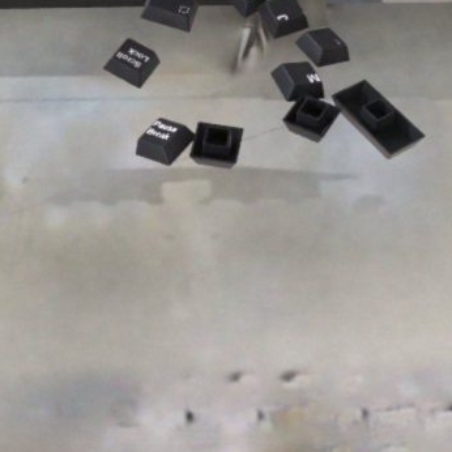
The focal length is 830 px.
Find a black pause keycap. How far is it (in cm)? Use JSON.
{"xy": [156, 141], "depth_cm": 31.3}
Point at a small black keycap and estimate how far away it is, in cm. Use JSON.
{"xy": [216, 143], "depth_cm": 32.0}
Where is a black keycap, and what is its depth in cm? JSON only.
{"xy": [325, 54], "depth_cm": 34.6}
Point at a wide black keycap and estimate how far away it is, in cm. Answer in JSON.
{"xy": [372, 119], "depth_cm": 32.1}
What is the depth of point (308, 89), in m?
0.335
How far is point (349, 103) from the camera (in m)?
0.338
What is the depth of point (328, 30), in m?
0.357
